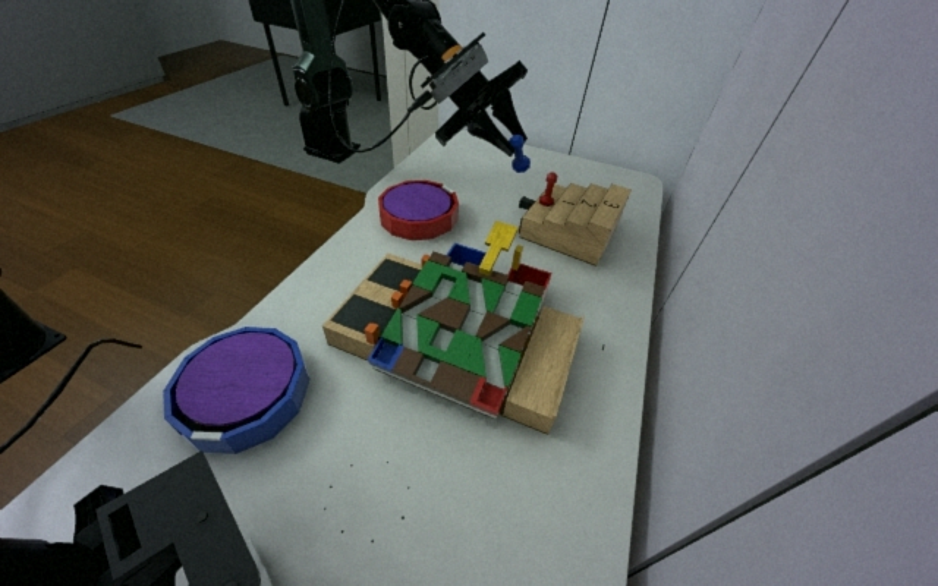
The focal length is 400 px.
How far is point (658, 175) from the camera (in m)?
0.96
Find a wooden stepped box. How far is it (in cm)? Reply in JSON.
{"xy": [584, 214], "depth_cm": 69.8}
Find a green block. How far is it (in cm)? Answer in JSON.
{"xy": [436, 277], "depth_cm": 56.0}
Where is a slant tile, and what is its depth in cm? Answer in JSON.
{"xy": [503, 358], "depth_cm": 49.0}
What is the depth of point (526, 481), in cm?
44.5
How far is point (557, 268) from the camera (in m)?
0.70
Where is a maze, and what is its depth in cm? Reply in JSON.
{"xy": [528, 400], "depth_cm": 46.9}
